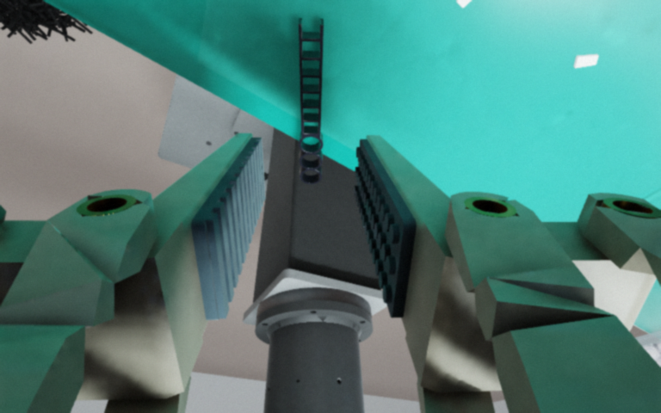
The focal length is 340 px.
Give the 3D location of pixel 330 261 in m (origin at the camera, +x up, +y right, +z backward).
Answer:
(-0.062, 0.000, -0.389)

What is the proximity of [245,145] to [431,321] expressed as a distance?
0.212ft

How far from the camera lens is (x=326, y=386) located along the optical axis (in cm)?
31.5

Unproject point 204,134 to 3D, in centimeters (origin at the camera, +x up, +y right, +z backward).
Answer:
(14.8, -25.9, -70.5)

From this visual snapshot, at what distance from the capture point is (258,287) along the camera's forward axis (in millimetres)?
434

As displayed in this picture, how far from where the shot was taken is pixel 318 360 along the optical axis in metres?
0.328

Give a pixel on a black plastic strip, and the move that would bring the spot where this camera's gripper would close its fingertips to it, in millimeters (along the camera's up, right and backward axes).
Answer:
(307, 71), offset (34, -1, -12)

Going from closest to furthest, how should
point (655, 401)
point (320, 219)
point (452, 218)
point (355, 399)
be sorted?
point (655, 401)
point (452, 218)
point (355, 399)
point (320, 219)

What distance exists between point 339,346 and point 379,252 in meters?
0.304

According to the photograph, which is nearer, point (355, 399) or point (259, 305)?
point (355, 399)

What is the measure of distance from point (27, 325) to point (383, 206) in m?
0.049

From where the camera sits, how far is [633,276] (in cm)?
4.1

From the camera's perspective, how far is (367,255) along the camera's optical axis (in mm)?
424

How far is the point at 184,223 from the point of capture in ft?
0.157

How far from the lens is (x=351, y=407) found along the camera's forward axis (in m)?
0.316

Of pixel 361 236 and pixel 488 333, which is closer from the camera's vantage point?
pixel 488 333

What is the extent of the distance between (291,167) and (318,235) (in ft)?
0.379

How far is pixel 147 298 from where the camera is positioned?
0.040 meters
